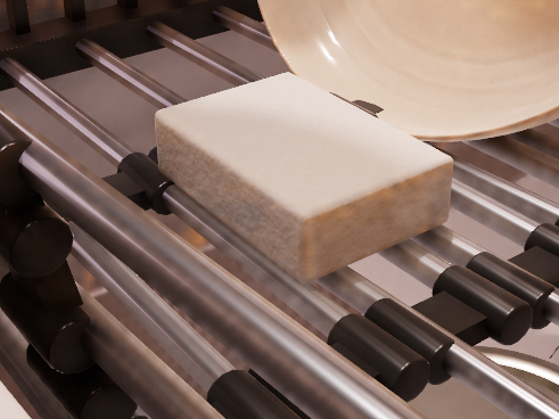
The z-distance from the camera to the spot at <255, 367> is 11.1 centimetres.
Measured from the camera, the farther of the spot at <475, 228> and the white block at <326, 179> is the spot at <475, 228>.
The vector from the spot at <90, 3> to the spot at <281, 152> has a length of 18.8 centimetres.
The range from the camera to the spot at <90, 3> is 40.2 centimetres.
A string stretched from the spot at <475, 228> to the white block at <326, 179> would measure 28.2 centimetres.
